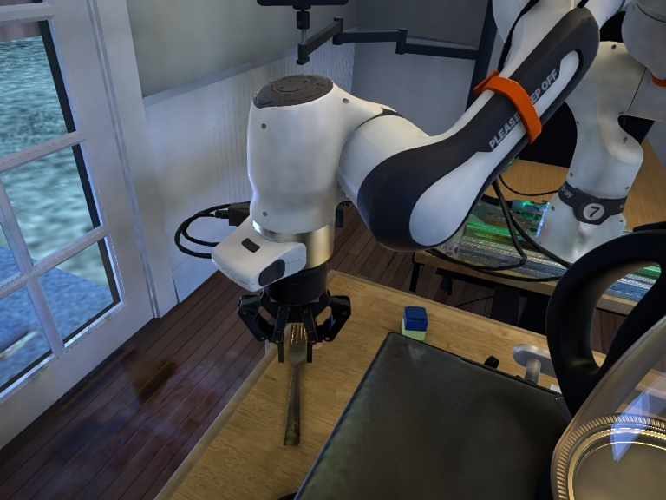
**Question:** From where this photo was taken, how far away is the blue toy block at pixel [410, 318], in cm? A rough figure will do.
**Answer:** 69 centimetres.

**Question:** am i right that the metal fork at pixel [294, 423] is further from camera than the spot at pixel [311, 76]
**Answer:** Yes.

**Question:** Out of the spot at pixel [153, 18] and the spot at pixel [576, 231], which is closer in?
**Answer:** The spot at pixel [576, 231].

**Question:** Looking at this photo, what's the depth of the spot at pixel [153, 141], in cm? A rough figure will do.
**Answer:** 170 centimetres.

**Question:** what depth is the spot at pixel [558, 341] at
(in cm) A rough figure will do.
**Answer:** 34 centimetres.

**Question:** For this photo, is the spot at pixel [563, 373] or the spot at pixel [191, 230] closer to the camera?
**Answer:** The spot at pixel [563, 373].

**Question:** Estimate the true distance between the spot at pixel [558, 341] and the blue toy block at pixel [410, 318]. (in cm) A rough figure will do.
**Answer:** 36 centimetres.

**Question:** For the log: distance between the spot at pixel [576, 231] and the metal fork at pixel [294, 423], in cm? A rough figure will do.
**Answer:** 66 centimetres.

